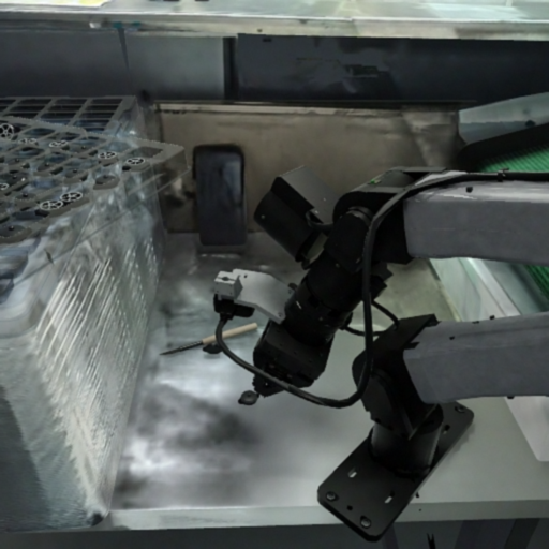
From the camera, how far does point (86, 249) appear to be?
49.4 cm

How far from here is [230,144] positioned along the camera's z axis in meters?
0.86

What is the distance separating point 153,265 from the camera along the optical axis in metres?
0.80

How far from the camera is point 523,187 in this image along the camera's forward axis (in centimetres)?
35.3

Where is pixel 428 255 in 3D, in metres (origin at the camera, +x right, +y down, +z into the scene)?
(0.114, -0.014, 0.400)

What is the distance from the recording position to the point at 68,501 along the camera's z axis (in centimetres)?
46.7

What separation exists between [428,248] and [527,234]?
2.72 inches

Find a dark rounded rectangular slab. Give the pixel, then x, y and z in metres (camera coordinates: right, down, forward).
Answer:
[227,176], at (-0.076, -0.160, 0.877)

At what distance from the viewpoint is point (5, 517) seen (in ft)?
1.54

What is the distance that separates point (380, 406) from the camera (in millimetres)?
475

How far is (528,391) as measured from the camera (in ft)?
1.30

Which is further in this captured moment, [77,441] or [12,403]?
[77,441]

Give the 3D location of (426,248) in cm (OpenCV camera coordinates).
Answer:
(11.2, -1.9, 39.7)

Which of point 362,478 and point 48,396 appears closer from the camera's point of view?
point 48,396

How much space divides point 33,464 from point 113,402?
115 mm

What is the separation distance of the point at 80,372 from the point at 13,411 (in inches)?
2.54

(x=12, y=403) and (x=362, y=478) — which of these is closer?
(x=12, y=403)

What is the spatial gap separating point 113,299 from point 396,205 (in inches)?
12.85
